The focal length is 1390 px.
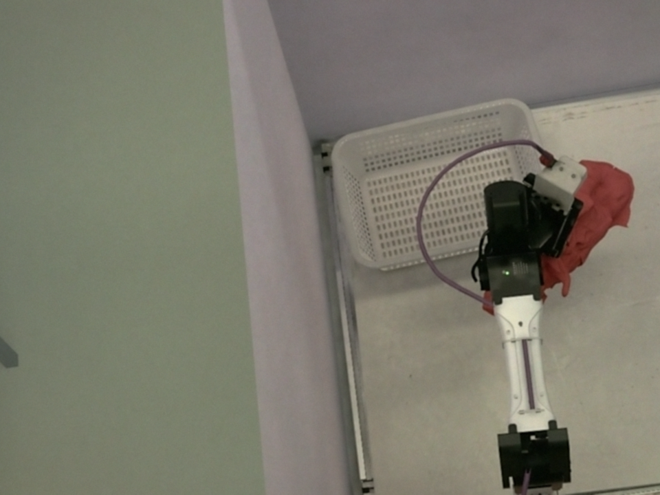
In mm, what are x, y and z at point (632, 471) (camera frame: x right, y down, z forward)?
(486, 360, 2228)

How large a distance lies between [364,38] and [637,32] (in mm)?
472

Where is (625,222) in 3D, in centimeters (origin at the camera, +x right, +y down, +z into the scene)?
(45.8, -3.9, 215.4)

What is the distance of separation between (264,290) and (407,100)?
37.77 inches

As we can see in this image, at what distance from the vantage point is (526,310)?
182.8cm

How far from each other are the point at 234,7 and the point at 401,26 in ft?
1.954

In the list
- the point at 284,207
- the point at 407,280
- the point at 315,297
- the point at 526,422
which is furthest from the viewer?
the point at 407,280

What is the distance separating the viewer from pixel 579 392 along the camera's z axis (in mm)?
2294

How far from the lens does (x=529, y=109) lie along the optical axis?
7.880ft

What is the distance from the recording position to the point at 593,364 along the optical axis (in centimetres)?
231.1

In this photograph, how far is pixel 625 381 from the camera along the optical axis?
229.1cm

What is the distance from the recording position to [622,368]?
90.60 inches

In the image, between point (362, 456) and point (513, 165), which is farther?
point (513, 165)

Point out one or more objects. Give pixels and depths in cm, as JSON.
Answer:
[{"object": "white plastic basket", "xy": [352, 160], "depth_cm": 246.3}]

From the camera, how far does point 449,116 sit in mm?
2419

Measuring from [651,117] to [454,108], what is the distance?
1.156 ft

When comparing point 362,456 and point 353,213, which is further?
point 353,213

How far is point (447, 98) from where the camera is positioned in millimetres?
2480
